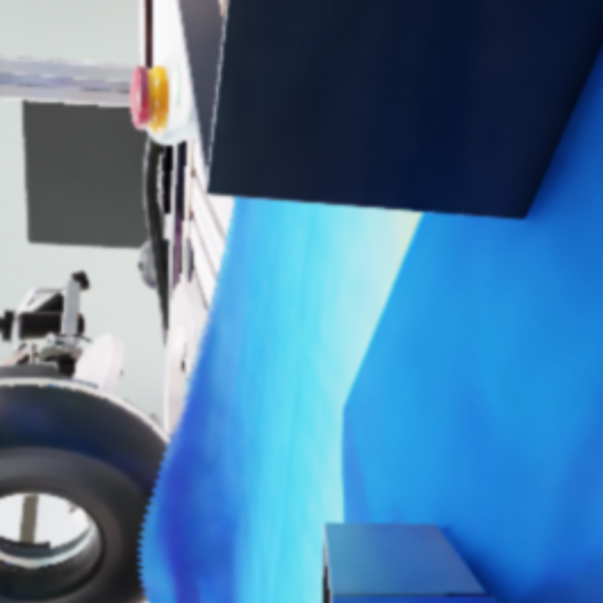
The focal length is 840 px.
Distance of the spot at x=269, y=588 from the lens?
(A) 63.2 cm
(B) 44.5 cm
B
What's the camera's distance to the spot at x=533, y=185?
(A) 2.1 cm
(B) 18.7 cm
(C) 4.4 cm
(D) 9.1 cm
B
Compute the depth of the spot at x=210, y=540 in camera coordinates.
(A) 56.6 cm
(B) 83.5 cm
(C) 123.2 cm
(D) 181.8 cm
A
